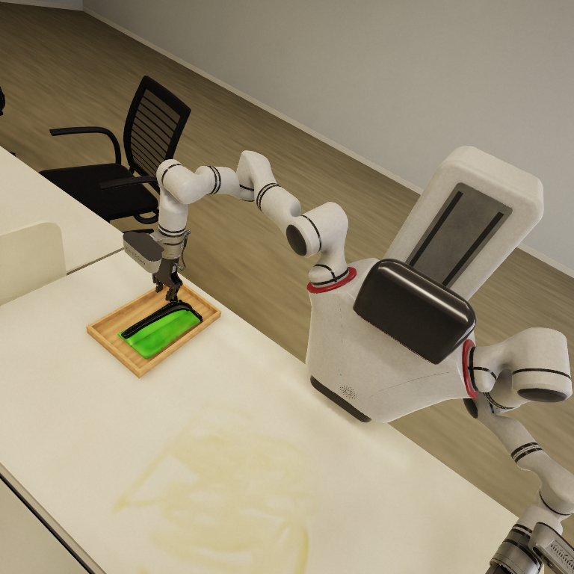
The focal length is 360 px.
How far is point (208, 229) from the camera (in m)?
2.75
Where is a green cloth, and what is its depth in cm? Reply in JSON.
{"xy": [176, 321], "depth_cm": 98.3}
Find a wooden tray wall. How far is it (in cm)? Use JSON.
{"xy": [111, 348], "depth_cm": 86.1}
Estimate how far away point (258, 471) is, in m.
0.78
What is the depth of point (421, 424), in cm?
201.4
